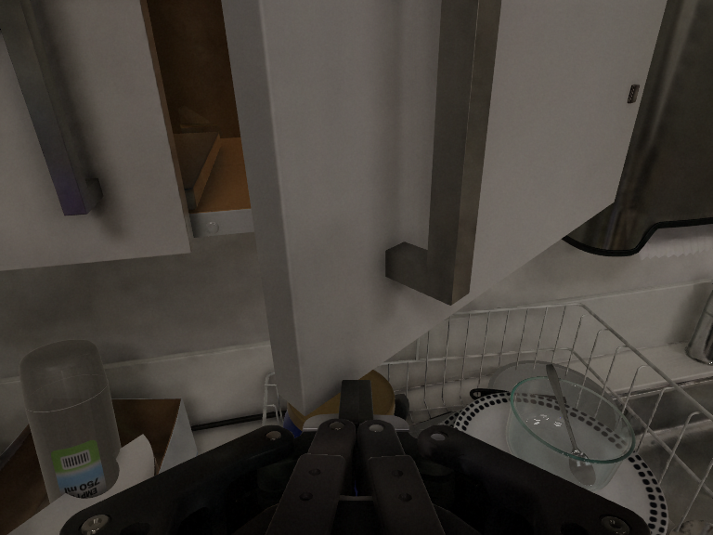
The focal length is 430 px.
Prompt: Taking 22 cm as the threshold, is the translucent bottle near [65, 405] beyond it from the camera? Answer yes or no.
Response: Yes.

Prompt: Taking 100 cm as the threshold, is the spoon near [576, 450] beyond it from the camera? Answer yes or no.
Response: No.

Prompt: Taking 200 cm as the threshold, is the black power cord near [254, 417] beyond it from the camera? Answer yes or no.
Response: No.

